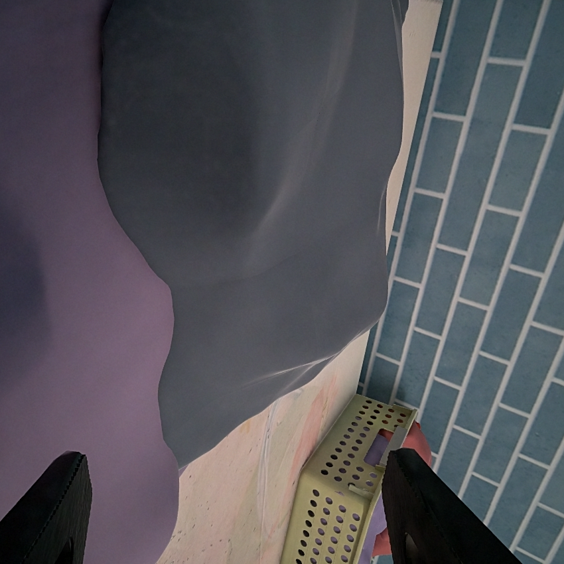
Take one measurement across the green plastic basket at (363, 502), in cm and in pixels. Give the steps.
Actual span: about 8.4 cm
Edges: (302, 468), (378, 498)
Apparent span = sqrt((378 - 302)^2 + (498 - 468)^2) = 82 px
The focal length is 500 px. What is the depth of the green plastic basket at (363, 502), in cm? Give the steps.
Depth = focal length * actual span / apparent span = 500 * 8.4 / 82 = 51.2 cm
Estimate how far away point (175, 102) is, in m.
0.11
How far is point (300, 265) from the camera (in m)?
0.17
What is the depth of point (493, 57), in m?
0.51
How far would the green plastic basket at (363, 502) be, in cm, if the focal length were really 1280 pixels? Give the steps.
Depth = focal length * actual span / apparent span = 1280 * 8.4 / 82 = 131.1 cm
